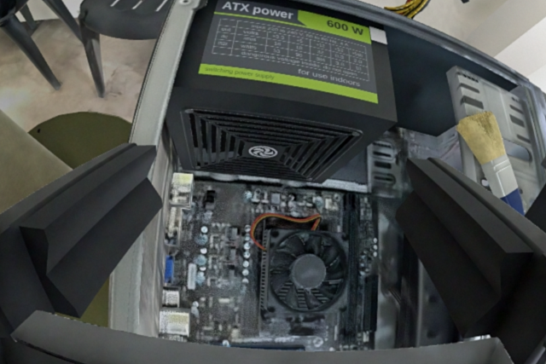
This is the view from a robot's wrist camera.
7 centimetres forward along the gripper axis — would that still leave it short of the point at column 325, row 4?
yes
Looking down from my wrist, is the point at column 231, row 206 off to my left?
yes
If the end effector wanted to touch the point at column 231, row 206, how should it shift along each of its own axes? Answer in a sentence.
In the end effector's own frame, reaching the point at column 231, row 206 takes a move of 5.5 centimetres to the left, 9.5 centimetres down and 16.3 centimetres forward.
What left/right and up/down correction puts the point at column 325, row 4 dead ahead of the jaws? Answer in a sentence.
Slide 2.7 centimetres to the right and 8.2 centimetres up.
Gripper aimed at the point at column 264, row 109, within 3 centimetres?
yes
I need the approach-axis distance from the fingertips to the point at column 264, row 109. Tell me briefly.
8.1 centimetres from the fingertips.
